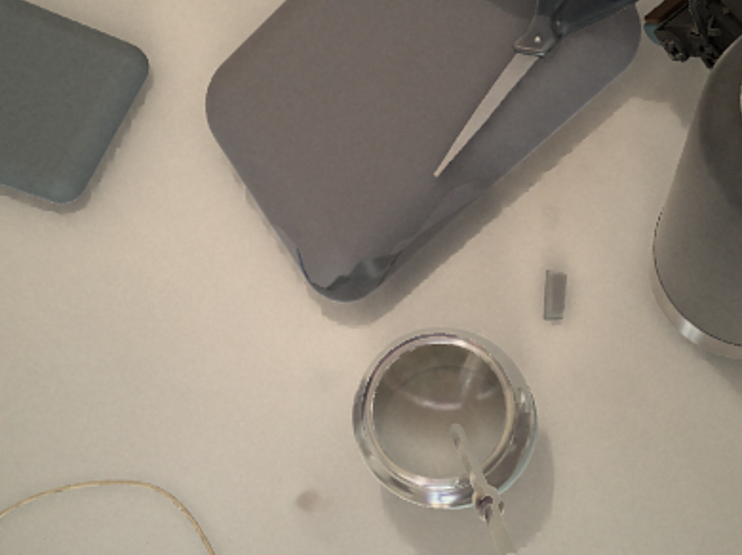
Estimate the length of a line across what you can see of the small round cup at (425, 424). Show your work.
Actual size: about 8.1 cm
Edges: (359, 454), (526, 380)
Size in the image = sqrt((526 - 359)^2 + (454 - 380)^2) = 183 px
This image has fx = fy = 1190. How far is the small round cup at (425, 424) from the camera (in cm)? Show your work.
Depth = focal length * actual size / size in the image = 1190 * 8.1 / 183 = 52.7 cm
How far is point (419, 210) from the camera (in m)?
0.58
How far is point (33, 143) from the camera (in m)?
0.64
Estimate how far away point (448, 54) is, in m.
0.60
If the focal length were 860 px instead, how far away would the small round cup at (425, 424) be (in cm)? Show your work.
Depth = focal length * actual size / size in the image = 860 * 8.1 / 183 = 38.1 cm
